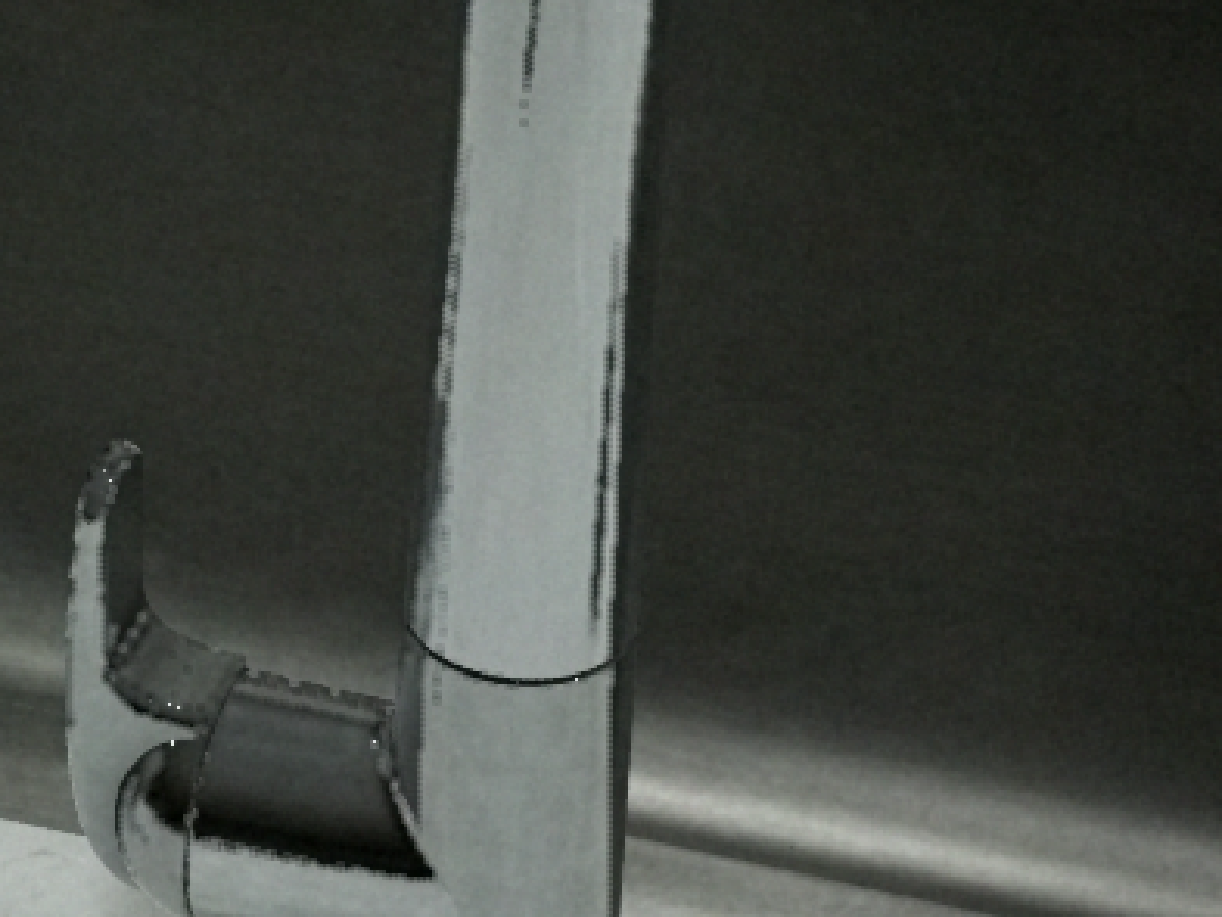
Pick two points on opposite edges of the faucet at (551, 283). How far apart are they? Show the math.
Real size: about 3.5 cm
Opposite edges: (432, 276), (658, 291)
Size in the image = sqrt((658 - 432)^2 + (291 - 276)^2) = 226 px
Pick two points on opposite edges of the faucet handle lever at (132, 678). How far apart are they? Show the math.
Real size: about 2.8 cm
Opposite edges: (65, 675), (232, 684)
Size in the image = sqrt((232 - 65)^2 + (684 - 675)^2) = 167 px
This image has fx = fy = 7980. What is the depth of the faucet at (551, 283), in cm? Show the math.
Distance from the camera = focal length * real size / size in the image = 7980 * 3.5 / 226 = 123.6 cm
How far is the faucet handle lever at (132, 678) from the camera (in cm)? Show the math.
Distance from the camera = focal length * real size / size in the image = 7980 * 2.8 / 167 = 133.8 cm
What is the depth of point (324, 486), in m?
1.867
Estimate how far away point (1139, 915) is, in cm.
181.5
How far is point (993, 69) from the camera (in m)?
1.758
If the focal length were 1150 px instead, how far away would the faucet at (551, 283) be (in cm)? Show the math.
Distance from the camera = focal length * real size / size in the image = 1150 * 3.5 / 226 = 17.8 cm
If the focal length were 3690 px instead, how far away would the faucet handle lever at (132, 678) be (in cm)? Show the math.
Distance from the camera = focal length * real size / size in the image = 3690 * 2.8 / 167 = 61.9 cm
